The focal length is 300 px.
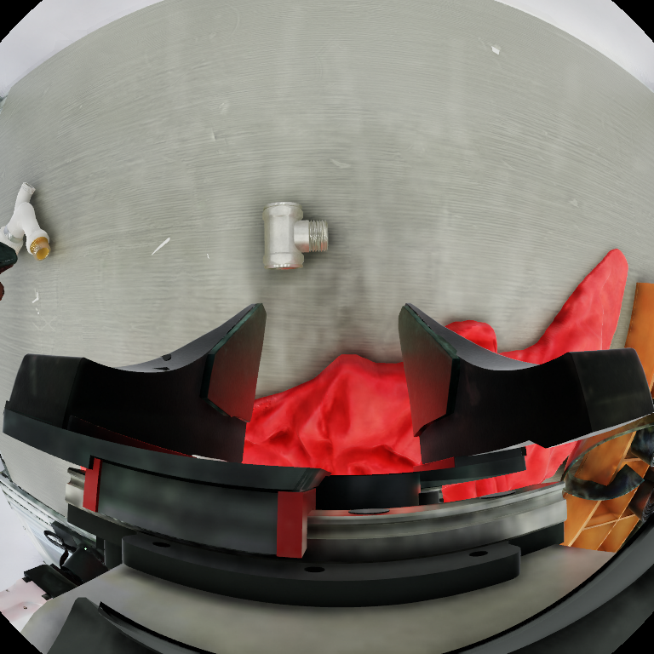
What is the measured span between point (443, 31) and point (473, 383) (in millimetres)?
311

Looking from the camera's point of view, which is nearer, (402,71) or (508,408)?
(508,408)

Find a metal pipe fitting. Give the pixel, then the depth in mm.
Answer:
[289, 247], 178 mm

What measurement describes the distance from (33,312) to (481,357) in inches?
15.66

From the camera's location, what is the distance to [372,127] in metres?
0.186

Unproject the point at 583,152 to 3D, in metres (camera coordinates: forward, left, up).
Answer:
(0.175, -0.246, 0.167)

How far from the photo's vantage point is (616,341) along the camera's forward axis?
0.200 metres

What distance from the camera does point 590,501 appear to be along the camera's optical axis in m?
0.184

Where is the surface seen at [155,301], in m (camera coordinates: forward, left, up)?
(0.210, 0.137, 0.021)

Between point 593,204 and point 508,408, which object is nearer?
point 508,408

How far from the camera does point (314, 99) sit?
0.183 meters

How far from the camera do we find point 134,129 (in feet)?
0.619

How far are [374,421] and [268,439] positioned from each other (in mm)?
78

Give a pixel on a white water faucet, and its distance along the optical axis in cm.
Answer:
[18, 228], 18.3 cm

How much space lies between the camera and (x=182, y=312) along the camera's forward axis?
0.211 m

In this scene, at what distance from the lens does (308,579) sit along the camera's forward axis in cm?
2.3

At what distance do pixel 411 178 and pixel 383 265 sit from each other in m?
0.068

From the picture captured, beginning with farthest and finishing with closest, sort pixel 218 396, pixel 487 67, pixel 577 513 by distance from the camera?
1. pixel 577 513
2. pixel 487 67
3. pixel 218 396

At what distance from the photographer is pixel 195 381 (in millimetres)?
80
